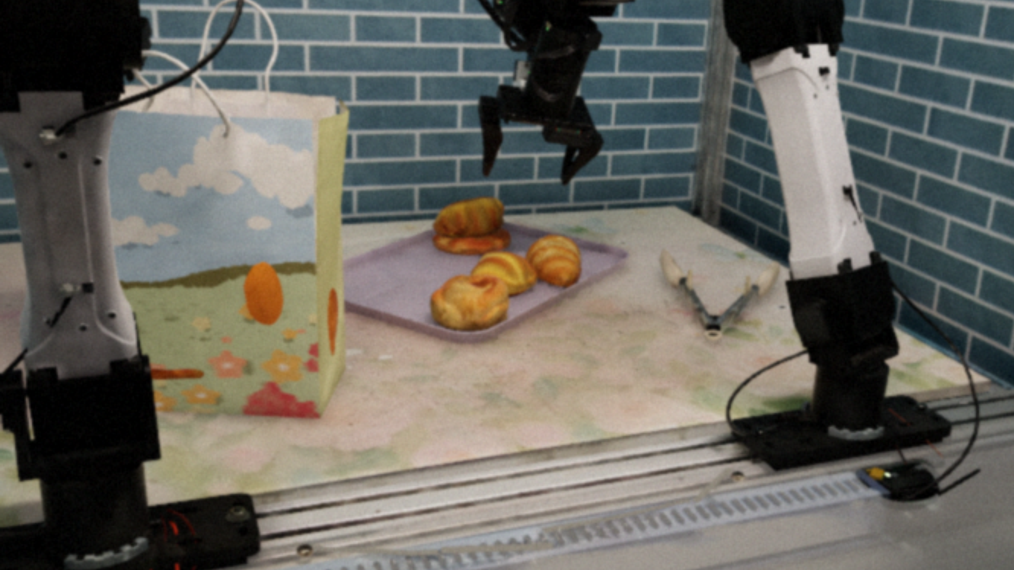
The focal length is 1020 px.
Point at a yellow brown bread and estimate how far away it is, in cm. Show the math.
Location: (472, 220)
Opposite edges: (437, 217), (502, 217)
Span in pixels = 502 − 437 = 65 px
True span ≈ 8.6 cm
Distance from the camera = focal length × true span / span in pixels = 1020 × 8.6 / 65 = 135.0 cm
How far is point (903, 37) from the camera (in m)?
1.250
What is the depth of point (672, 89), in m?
1.624
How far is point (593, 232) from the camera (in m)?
1.500
